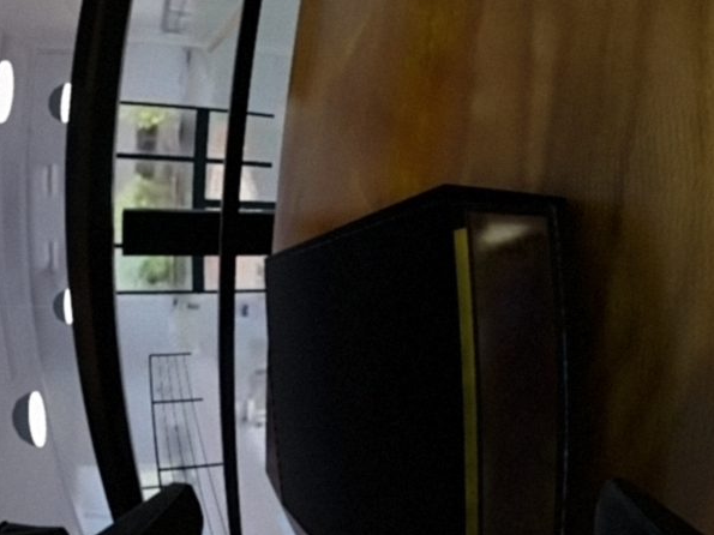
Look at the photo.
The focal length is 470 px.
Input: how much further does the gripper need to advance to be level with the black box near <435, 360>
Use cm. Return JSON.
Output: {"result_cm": 7.2}
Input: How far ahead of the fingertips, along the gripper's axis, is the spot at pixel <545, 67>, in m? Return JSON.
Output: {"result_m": 0.151}
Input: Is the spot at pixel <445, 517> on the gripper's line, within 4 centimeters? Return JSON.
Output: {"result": false}
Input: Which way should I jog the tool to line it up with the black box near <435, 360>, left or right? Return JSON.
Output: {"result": "right"}
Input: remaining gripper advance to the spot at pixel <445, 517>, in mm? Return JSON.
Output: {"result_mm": 43}
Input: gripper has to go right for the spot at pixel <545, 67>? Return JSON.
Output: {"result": true}
